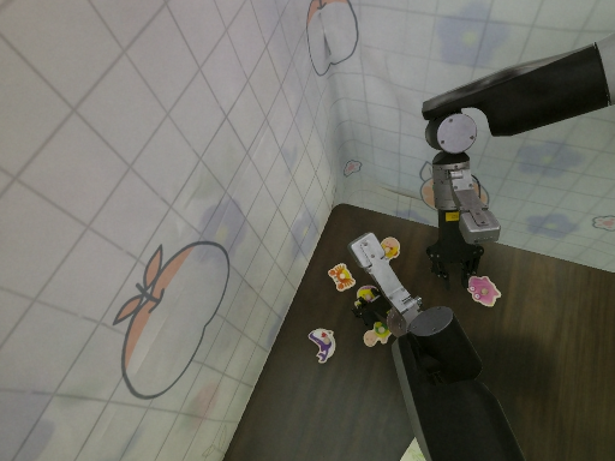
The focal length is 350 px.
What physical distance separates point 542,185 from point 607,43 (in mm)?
433

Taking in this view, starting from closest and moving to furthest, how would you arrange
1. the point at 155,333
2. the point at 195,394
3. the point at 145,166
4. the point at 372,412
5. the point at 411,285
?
the point at 145,166 → the point at 155,333 → the point at 195,394 → the point at 372,412 → the point at 411,285

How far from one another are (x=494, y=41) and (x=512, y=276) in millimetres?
431

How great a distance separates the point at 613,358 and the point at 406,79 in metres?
0.624

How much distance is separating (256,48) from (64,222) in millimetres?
334

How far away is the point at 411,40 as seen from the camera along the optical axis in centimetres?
63.9

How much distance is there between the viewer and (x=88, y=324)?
1.089 ft

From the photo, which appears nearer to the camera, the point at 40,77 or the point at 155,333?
the point at 40,77

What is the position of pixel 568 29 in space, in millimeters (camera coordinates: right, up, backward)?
(380, 293, -514)

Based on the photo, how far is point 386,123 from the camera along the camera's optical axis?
82.7 centimetres

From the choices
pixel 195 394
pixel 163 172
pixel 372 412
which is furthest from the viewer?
pixel 372 412

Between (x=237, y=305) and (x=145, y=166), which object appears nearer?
(x=145, y=166)

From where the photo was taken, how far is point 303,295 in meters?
0.756

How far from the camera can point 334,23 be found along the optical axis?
66.7 cm

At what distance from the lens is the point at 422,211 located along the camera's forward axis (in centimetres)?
106.2

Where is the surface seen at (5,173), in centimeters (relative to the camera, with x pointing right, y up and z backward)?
(-20.6, 3.9, -24.1)

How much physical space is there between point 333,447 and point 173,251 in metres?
0.455

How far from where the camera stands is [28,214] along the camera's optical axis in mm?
261

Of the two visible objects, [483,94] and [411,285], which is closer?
[483,94]

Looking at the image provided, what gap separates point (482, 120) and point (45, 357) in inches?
30.50

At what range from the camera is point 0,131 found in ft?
0.762

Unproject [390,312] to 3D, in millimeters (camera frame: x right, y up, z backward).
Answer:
(131, -129, -552)

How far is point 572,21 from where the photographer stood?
50.3 cm
